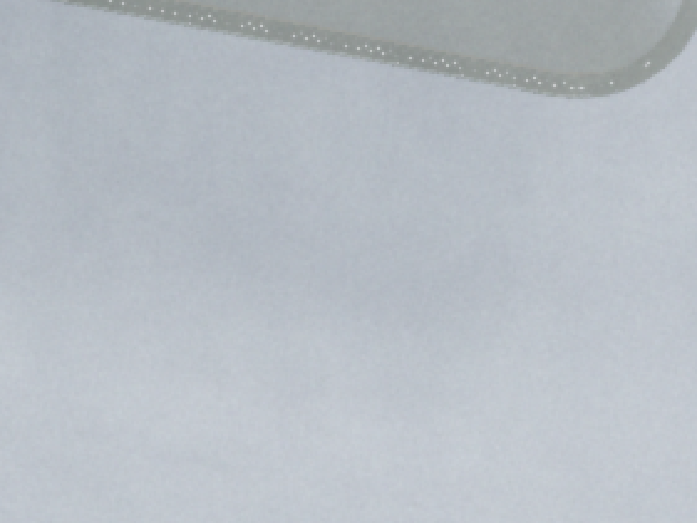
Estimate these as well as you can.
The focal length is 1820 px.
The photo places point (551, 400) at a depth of 29 centimetres.
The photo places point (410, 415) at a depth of 30 centimetres.
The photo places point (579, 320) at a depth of 29 centimetres.
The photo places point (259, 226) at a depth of 28 centimetres.
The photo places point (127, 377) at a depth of 30 centimetres.
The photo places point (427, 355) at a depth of 29 centimetres.
